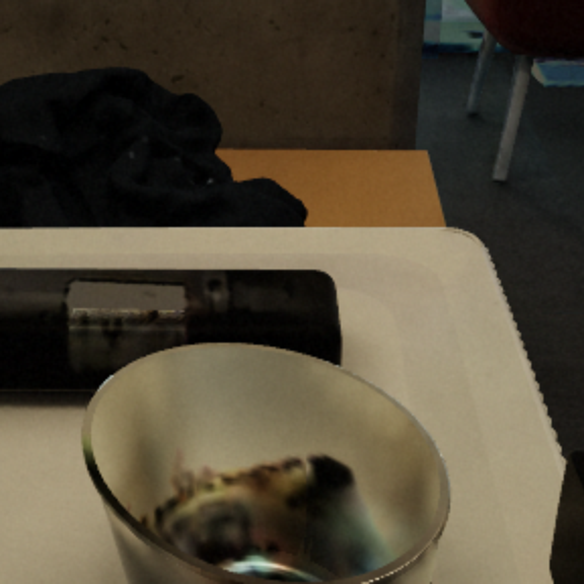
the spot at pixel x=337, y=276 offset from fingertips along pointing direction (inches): 9.1
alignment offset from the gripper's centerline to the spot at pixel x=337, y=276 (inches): right by 1.1, down by 3.8
